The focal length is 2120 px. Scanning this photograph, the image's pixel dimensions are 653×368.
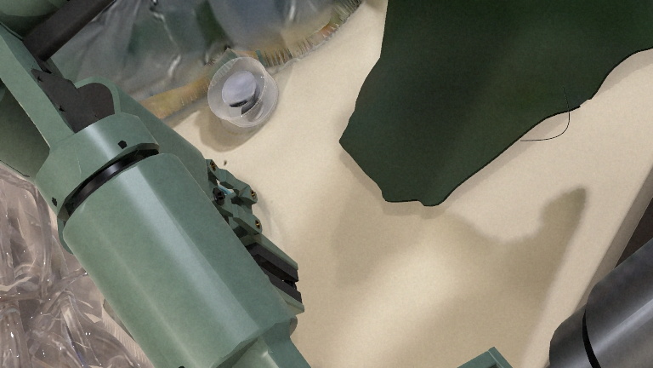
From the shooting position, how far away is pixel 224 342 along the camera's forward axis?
888 millimetres

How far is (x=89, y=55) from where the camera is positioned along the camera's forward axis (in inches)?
53.33

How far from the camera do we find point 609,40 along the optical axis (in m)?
1.24

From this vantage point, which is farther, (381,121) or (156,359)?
(381,121)

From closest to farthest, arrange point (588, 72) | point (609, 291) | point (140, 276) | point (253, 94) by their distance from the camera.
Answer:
point (609, 291) → point (140, 276) → point (588, 72) → point (253, 94)

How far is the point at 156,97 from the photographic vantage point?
54.35 inches

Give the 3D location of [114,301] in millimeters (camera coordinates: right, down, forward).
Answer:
(-91, 51, 913)

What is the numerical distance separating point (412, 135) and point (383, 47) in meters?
0.07

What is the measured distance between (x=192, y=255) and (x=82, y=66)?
48.4 cm

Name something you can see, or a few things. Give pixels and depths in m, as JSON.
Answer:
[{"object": "pale disc", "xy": [239, 88], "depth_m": 1.363}]

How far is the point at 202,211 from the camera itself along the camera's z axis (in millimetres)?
914

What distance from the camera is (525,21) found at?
4.197 ft

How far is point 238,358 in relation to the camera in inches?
35.33

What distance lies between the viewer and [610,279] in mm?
833

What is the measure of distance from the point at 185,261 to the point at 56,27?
12.9cm

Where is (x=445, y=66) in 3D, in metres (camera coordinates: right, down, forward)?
(0.073, -0.071, 1.297)

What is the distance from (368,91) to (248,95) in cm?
8.5

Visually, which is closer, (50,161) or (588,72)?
(50,161)
